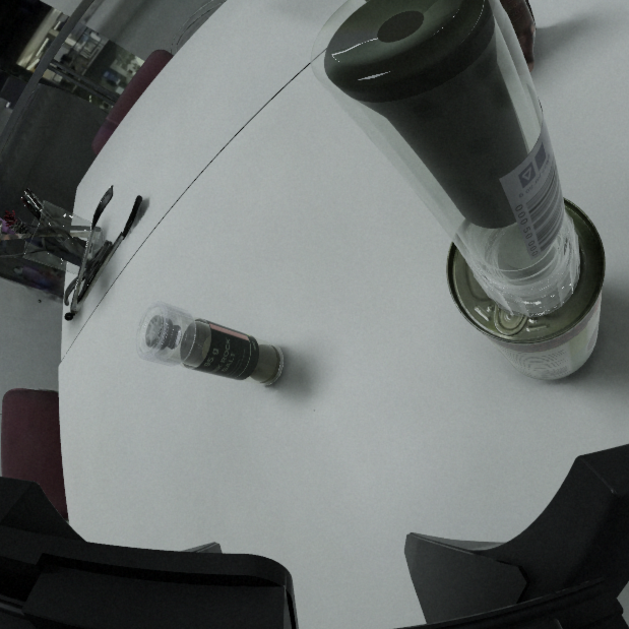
For pixel (x=134, y=591) versus the clear spice shaker located at (x=172, y=347), the deeper object is the clear spice shaker located at (x=172, y=347).
The depth of pixel (x=247, y=353) is 13.4 inches.
The estimated distance from pixel (x=247, y=353) to the clear spice shaker located at (x=172, y=347) is 2.9 inches.
Weighing pixel (x=126, y=242) against pixel (x=287, y=50) for camera distance, the nearer is pixel (x=287, y=50).
Going straight from pixel (x=442, y=622) to pixel (x=619, y=501) covers 1.2 inches.
The distance between the lens and pixel (x=584, y=523) is 1.8 inches.
distance from pixel (x=287, y=50) to pixel (x=134, y=591) is roughly 28.3 inches
The camera is separated from pixel (x=619, y=501) by 1.6 inches.
